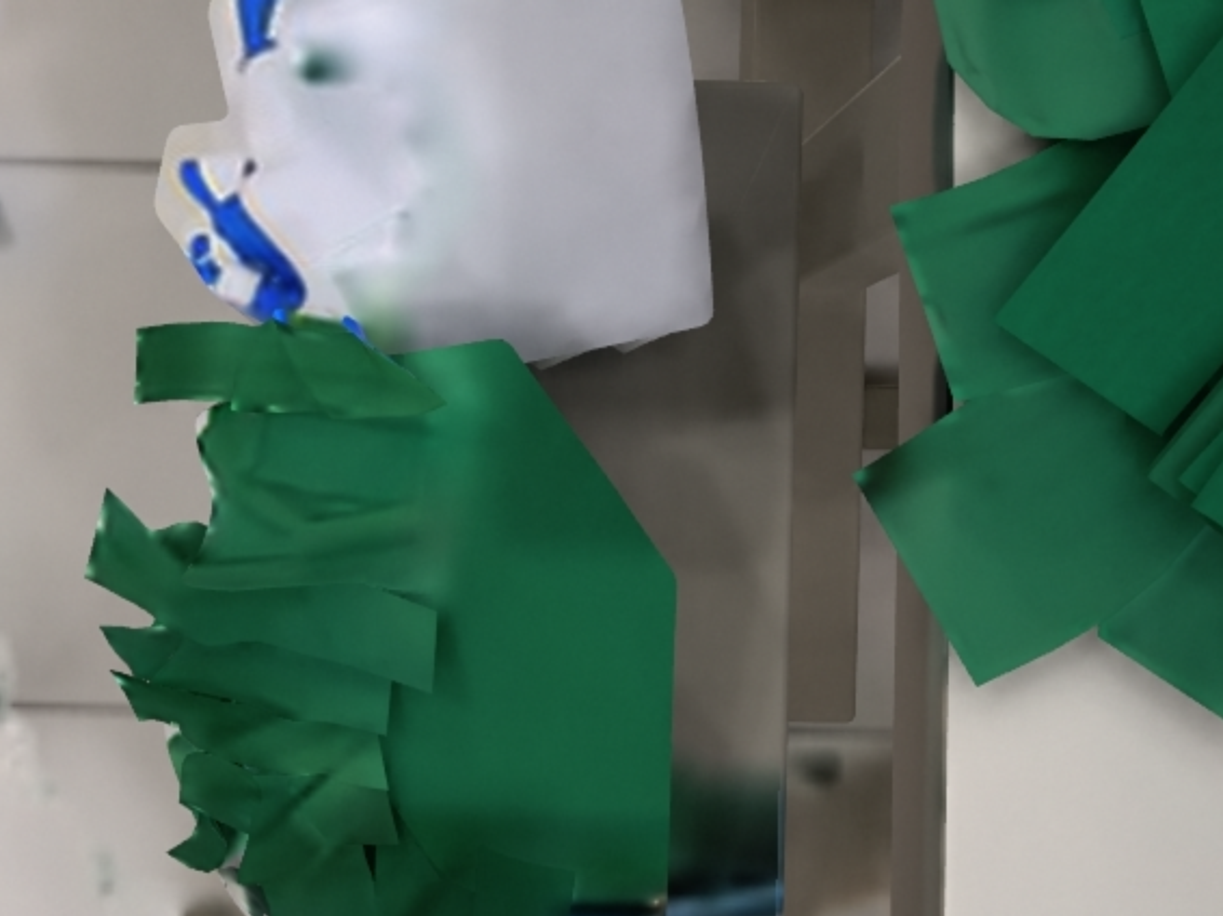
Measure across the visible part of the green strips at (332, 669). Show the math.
Physical span ≈ 20.8 cm
Endpoints: (125, 663), (673, 680)
Apparent span = √((673 - 125)² + (680 - 663)²) = 548 px
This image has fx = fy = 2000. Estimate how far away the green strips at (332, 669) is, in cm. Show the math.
Distance from the camera = focal length · physical span / apparent span = 2000 · 20.8 / 548 = 75.9 cm
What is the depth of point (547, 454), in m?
0.689
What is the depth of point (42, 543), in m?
1.128
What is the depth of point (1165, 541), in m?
0.376
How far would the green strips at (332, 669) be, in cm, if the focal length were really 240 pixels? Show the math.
Distance from the camera = focal length · physical span / apparent span = 240 · 20.8 / 548 = 9.1 cm
